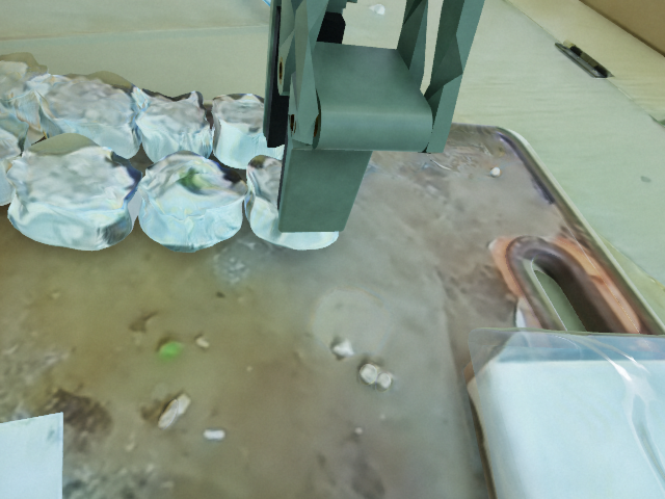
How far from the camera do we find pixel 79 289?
0.474ft

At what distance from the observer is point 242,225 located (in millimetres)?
178

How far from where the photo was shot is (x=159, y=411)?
0.13 metres

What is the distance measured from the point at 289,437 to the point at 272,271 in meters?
0.06

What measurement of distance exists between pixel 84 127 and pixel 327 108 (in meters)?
0.13

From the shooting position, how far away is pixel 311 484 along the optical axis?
123 millimetres

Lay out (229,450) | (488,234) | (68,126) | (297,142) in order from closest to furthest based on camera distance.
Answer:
(297,142) → (229,450) → (68,126) → (488,234)

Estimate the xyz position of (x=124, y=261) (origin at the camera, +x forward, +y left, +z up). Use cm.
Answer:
(15.5, 7.3, -0.4)

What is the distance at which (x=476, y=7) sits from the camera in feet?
0.26

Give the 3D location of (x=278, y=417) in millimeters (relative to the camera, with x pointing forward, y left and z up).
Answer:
(132, 16, -50)

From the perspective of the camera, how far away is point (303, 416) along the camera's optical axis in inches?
5.29

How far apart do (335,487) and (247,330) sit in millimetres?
55

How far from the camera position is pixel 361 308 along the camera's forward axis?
0.17m

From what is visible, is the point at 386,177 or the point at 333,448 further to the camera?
the point at 386,177

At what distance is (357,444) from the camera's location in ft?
0.43

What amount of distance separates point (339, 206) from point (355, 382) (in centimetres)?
5.8

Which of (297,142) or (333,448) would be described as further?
(333,448)
